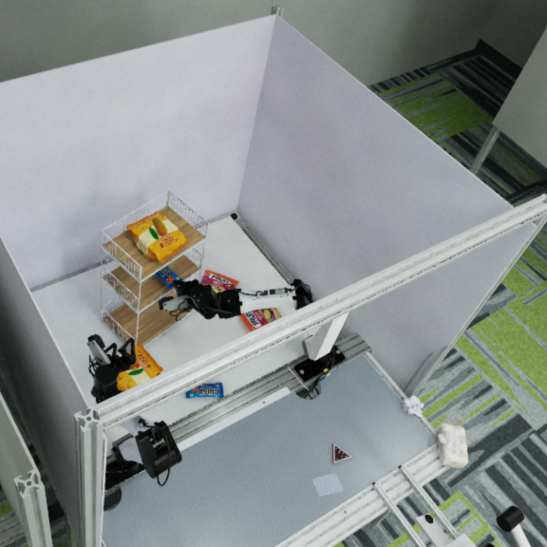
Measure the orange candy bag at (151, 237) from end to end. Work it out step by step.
Actual span: about 14.3 cm
Edges: (138, 248), (172, 223)
Span in pixels = sqrt((172 - 138)^2 + (248 - 223)^2) = 42 px
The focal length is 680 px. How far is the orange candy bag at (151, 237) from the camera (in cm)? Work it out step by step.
Depth = focal length * actual span / span in pixels = 680 * 14.3 / 42 = 231.5 cm
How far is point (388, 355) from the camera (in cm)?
252.4
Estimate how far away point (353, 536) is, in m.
2.920
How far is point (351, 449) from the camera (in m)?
2.315
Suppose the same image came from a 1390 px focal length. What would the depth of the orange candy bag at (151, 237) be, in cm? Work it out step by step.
Depth = focal length * actual span / span in pixels = 1390 * 14.3 / 42 = 473.3 cm
